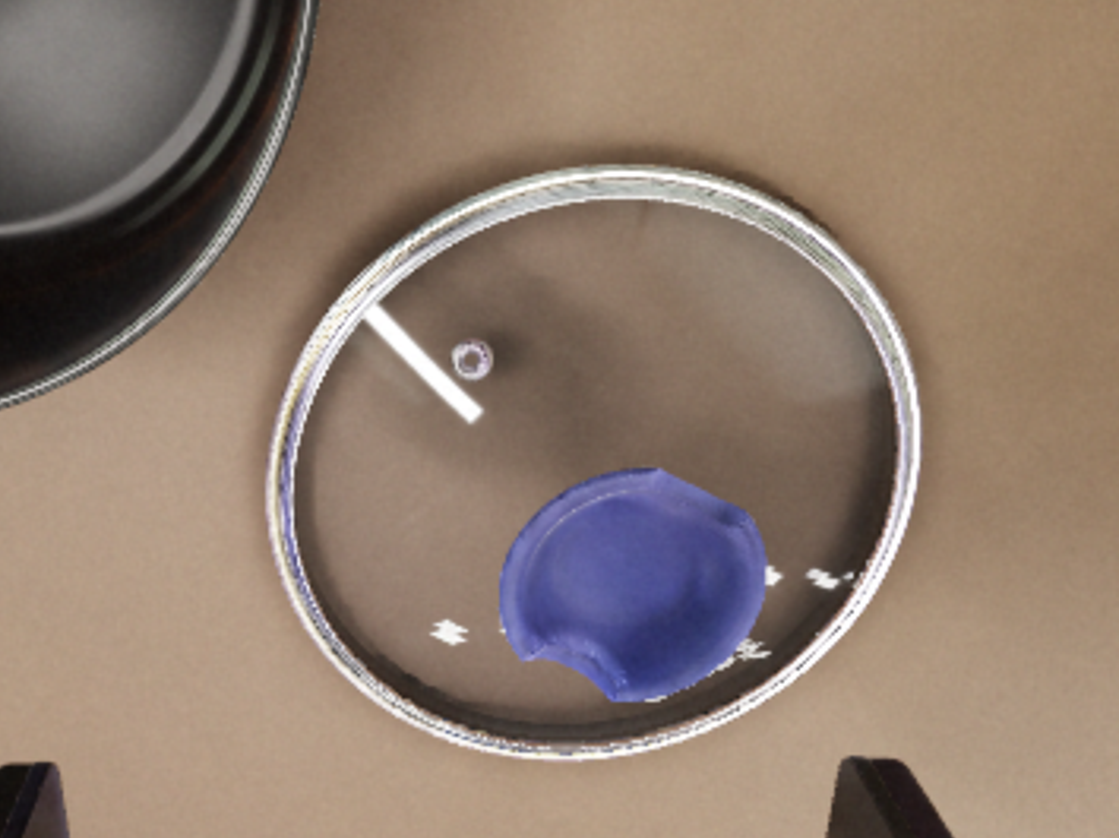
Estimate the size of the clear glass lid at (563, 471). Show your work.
Actual span ≈ 16.9 cm
Opposite edges: (278, 567), (909, 357)
Span in the image = √((909 - 278)² + (567 - 357)²) = 665 px
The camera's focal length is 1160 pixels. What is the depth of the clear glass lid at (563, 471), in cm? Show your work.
Distance = focal length × actual span / span in the image = 1160 × 16.9 / 665 = 29.5 cm
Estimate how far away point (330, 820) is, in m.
0.364
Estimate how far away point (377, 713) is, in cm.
34.6
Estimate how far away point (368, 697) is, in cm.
33.2
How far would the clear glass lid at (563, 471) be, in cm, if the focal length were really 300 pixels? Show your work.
Distance = focal length × actual span / span in the image = 300 × 16.9 / 665 = 7.6 cm
